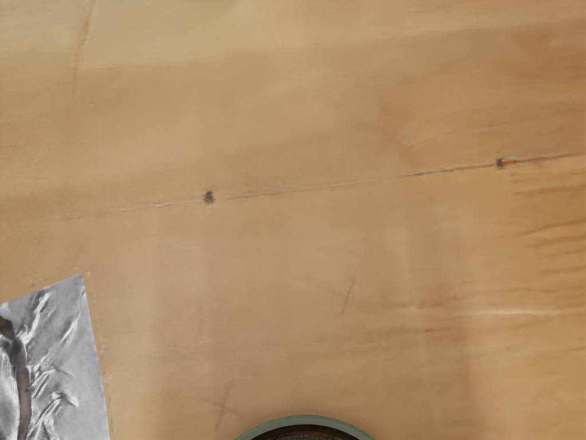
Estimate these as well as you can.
The camera is separated from the surface at <438, 217> by 11 inches.
The camera is separated from the surface at <110, 253> by 11 inches.
The camera is separated from the surface at <372, 409> by 10 inches.
The camera is separated from the surface at <165, 352> by 10 inches.
